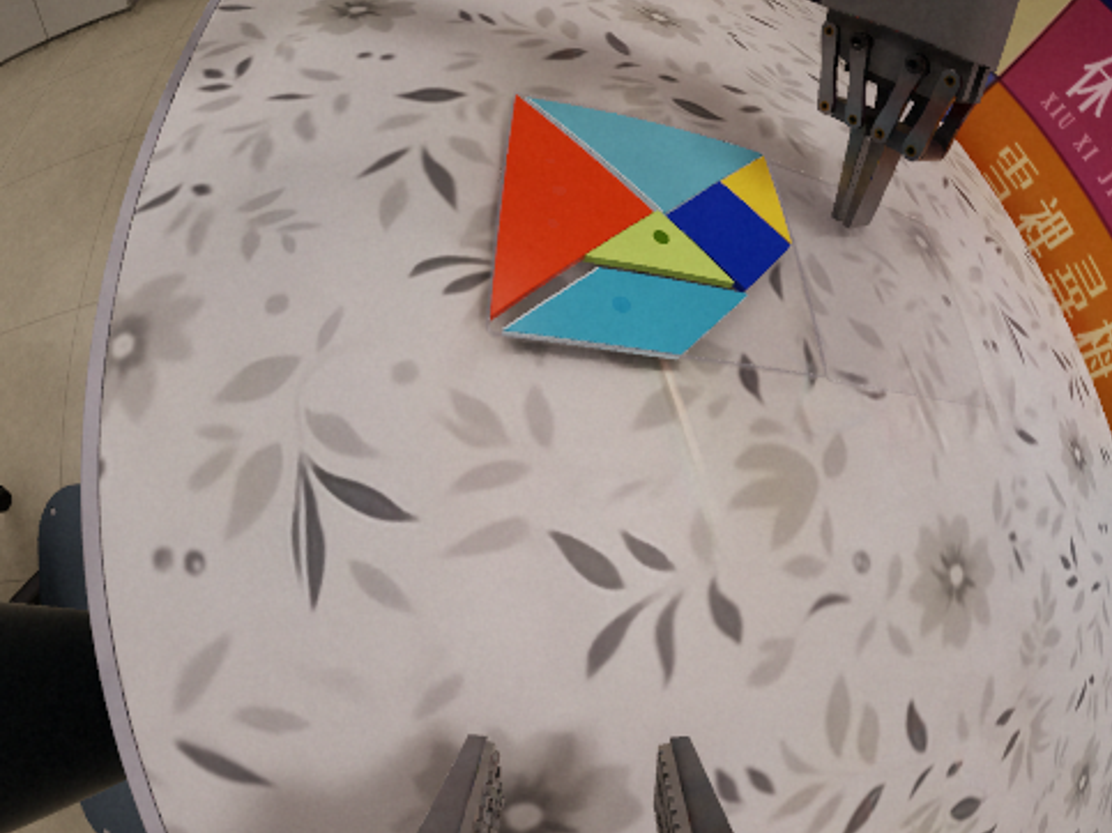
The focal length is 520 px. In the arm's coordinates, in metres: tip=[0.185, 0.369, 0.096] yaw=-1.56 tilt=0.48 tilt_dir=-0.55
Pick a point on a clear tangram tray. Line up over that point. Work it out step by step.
Clear tangram tray: pixel (903, 318)
Spot straight below the gripper: (546, 741)
Error right in the image ≈ 0.197 m
Error up in the image ≈ 0.188 m
Image right, in the arm's axes = (cos(yaw), sin(yaw)) = (cos(-1.56), sin(-1.56)) = (0.011, -1.000)
Image up, in the arm's axes = (-sin(yaw), cos(yaw)) = (1.000, 0.011)
Move = error right × image right + error up × image up = 0.197 × (0.011, -1.000) + 0.188 × (1.000, 0.011) = (0.190, -0.195) m
Goal = tip + move = (0.185, 0.369) + (0.190, -0.195) = (0.375, 0.174) m
Distance to move = √(0.190² + (-0.195)²) = 0.272 m
Lined up already (within 0.02 m)? 0.272 ≥ 0.02, so no
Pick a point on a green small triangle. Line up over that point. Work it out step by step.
Green small triangle: pixel (636, 247)
Spot straight below the gripper: (546, 741)
Error right in the image ≈ 0.031 m
Error up in the image ≈ 0.184 m
Image right, in the arm's axes = (cos(yaw), sin(yaw)) = (cos(-1.56), sin(-1.56)) = (0.011, -1.000)
Image up, in the arm's axes = (-sin(yaw), cos(yaw)) = (1.000, 0.011)
Move = error right × image right + error up × image up = 0.031 × (0.011, -1.000) + 0.184 × (1.000, 0.011) = (0.184, -0.029) m
Goal = tip + move = (0.185, 0.369) + (0.184, -0.029) = (0.369, 0.340) m
Distance to move = √(0.184² + (-0.029)²) = 0.186 m
Lined up already (within 0.02 m)? 0.186 ≥ 0.02, so no
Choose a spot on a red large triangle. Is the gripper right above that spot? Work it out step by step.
Red large triangle: pixel (551, 169)
Spot straight below the gripper: (546, 741)
Error right in the image ≈ -0.007 m
Error up in the image ≈ 0.221 m
Image right, in the arm's axes = (cos(yaw), sin(yaw)) = (cos(-1.56), sin(-1.56)) = (0.011, -1.000)
Image up, in the arm's axes = (-sin(yaw), cos(yaw)) = (1.000, 0.011)
Move = error right × image right + error up × image up = -0.007 × (0.011, -1.000) + 0.221 × (1.000, 0.011) = (0.221, 0.009) m
Goal = tip + move = (0.185, 0.369) + (0.221, 0.009) = (0.406, 0.378) m
Distance to move = √(0.221² + 0.009²) = 0.221 m
Lined up (within 0.02 m)? 0.221 ≥ 0.02, so no
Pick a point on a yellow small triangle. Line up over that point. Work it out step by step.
Yellow small triangle: pixel (756, 199)
Spot straight below the gripper: (546, 741)
Error right in the image ≈ 0.100 m
Error up in the image ≈ 0.236 m
Image right, in the arm's axes = (cos(yaw), sin(yaw)) = (cos(-1.56), sin(-1.56)) = (0.011, -1.000)
Image up, in the arm's axes = (-sin(yaw), cos(yaw)) = (1.000, 0.011)
Move = error right × image right + error up × image up = 0.100 × (0.011, -1.000) + 0.236 × (1.000, 0.011) = (0.237, -0.097) m
Goal = tip + move = (0.185, 0.369) + (0.237, -0.097) = (0.422, 0.272) m
Distance to move = √(0.237² + (-0.097)²) = 0.256 m
Lined up already (within 0.02 m)? 0.256 ≥ 0.02, so no
